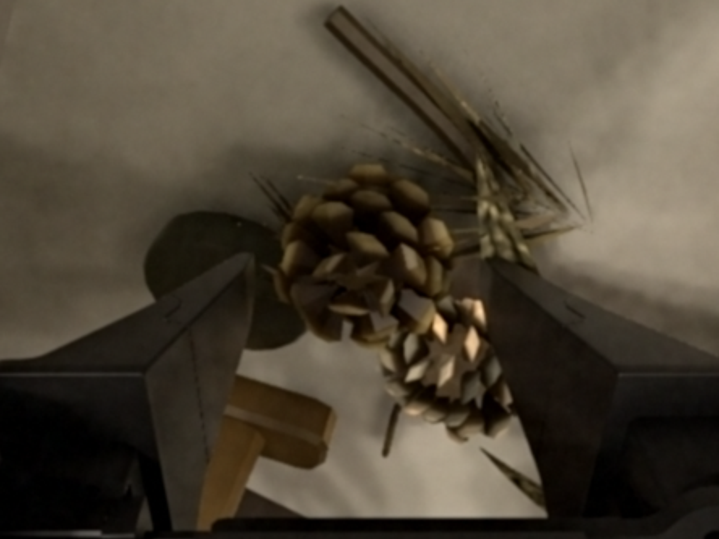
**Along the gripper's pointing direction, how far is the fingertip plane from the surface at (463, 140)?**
0.008 meters along the approach axis.

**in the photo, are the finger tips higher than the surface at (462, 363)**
Yes.

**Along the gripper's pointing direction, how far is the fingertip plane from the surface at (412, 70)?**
0.010 meters along the approach axis.

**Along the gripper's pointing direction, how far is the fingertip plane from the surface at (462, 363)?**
0.006 meters along the approach axis.

